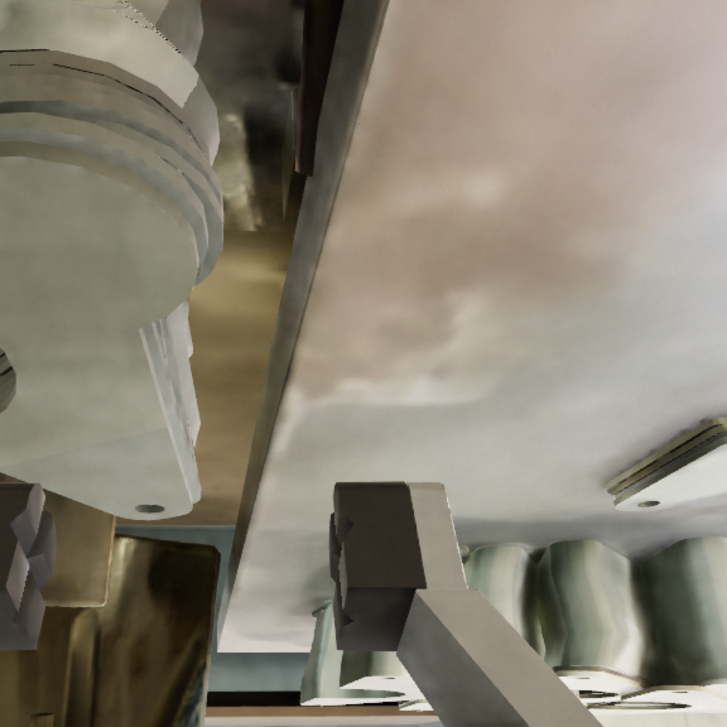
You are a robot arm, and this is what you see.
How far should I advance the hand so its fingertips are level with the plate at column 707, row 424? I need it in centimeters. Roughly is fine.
About 8 centimeters, forward only.
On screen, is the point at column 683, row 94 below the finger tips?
Nope.
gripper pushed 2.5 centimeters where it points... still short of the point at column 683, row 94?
Yep
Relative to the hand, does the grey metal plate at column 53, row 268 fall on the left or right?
The answer is left.
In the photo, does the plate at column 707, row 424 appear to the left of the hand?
Nope
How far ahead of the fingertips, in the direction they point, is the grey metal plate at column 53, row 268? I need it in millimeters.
11 millimeters.
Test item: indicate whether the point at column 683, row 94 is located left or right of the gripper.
Right, judging by the image.
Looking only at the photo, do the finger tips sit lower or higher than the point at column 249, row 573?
In the photo, the finger tips appear higher than the point at column 249, row 573.
